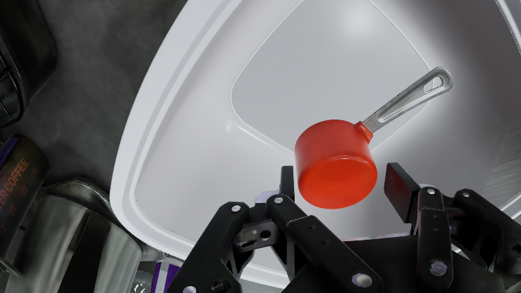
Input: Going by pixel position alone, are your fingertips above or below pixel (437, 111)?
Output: below
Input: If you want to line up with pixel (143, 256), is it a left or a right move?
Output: left
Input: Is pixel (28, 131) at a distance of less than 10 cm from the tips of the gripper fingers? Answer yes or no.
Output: no
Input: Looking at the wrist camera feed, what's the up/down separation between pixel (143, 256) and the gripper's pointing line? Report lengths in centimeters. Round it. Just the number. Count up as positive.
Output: -17
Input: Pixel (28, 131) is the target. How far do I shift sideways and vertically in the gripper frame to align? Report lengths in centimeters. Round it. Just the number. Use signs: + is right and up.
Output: (-28, 3)
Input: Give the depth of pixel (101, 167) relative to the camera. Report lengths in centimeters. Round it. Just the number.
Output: 21
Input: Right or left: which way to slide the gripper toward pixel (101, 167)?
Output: left
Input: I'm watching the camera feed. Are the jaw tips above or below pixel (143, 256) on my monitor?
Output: above
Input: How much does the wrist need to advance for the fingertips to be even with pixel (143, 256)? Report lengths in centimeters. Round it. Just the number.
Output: 8
